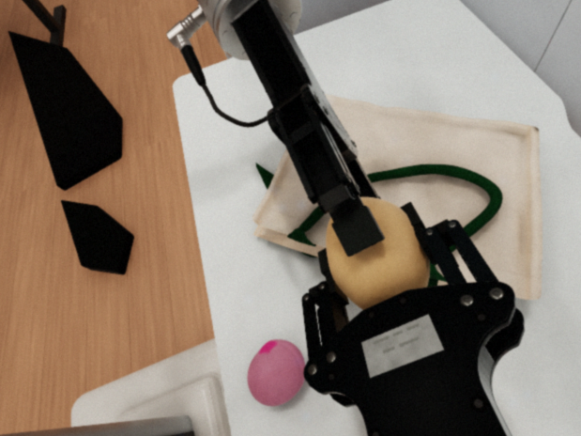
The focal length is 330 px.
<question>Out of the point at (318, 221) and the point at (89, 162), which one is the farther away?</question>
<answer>The point at (89, 162)</answer>
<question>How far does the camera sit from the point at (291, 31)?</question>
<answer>0.217 m</answer>
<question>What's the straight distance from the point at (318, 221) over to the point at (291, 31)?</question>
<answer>0.236 m</answer>
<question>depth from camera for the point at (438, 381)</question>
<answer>0.107 m</answer>
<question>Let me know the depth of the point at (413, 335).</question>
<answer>0.122 m</answer>
